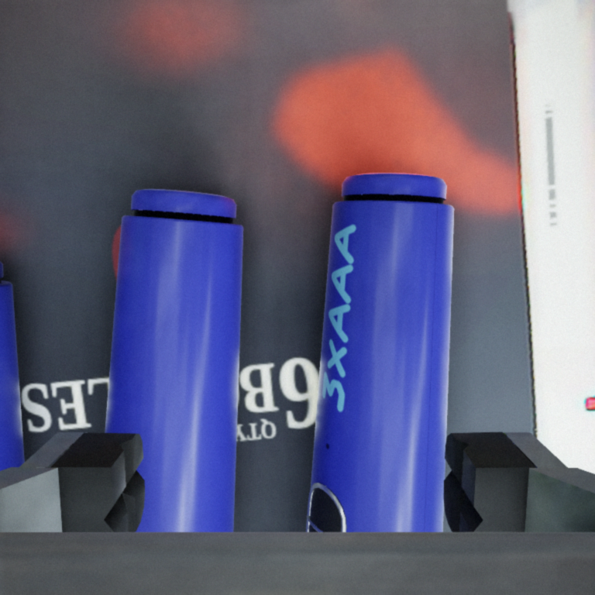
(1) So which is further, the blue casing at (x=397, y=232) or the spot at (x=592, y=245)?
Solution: I'd go with the spot at (x=592, y=245).
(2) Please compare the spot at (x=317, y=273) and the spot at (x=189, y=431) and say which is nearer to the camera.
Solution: It looks like the spot at (x=189, y=431) is nearer.
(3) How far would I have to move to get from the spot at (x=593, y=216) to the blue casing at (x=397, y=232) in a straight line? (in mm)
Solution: Best guess: 74 mm.
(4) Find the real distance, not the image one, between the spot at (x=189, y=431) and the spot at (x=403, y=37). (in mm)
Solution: ~125 mm
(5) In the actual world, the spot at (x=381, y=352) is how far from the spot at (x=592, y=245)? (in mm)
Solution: Best guess: 82 mm.
